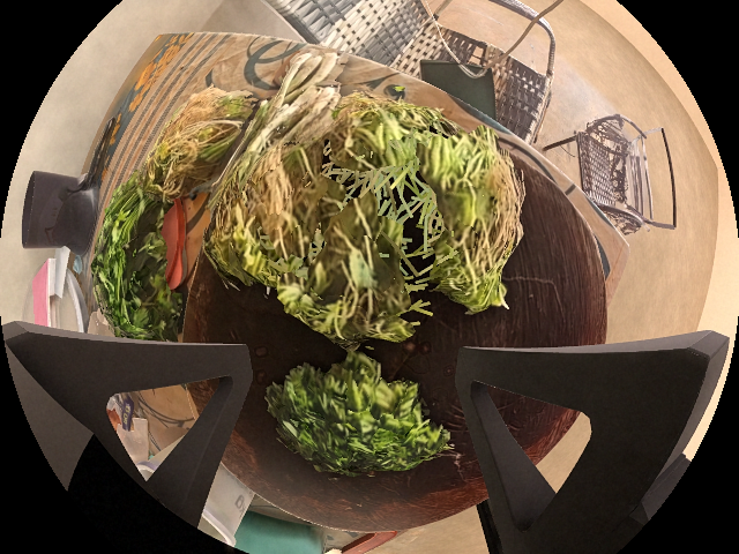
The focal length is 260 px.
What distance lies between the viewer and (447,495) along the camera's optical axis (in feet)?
0.558

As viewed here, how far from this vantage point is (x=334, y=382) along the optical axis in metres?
0.163

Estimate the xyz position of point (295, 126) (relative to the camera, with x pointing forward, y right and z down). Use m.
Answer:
(0.178, -0.061, -0.123)

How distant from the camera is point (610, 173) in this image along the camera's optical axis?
2.317ft

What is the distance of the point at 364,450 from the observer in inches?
5.83

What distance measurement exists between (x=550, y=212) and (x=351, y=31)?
684mm

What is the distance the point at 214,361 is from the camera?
0.061 m

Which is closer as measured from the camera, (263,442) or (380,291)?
(380,291)

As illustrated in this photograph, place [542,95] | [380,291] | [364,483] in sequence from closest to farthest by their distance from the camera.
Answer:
[380,291]
[364,483]
[542,95]

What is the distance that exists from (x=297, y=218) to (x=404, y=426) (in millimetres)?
147

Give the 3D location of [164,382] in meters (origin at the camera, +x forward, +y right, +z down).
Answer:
(0.040, -0.045, 0.023)

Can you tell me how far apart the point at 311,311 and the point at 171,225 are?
227mm

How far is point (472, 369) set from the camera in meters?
0.069

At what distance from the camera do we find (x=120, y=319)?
165 mm

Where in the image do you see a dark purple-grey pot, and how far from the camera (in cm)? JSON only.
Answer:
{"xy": [87, 212], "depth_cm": 22.0}

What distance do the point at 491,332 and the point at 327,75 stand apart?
25.9 cm

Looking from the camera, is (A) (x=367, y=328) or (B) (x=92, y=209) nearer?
(A) (x=367, y=328)

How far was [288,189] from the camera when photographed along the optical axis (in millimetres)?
124
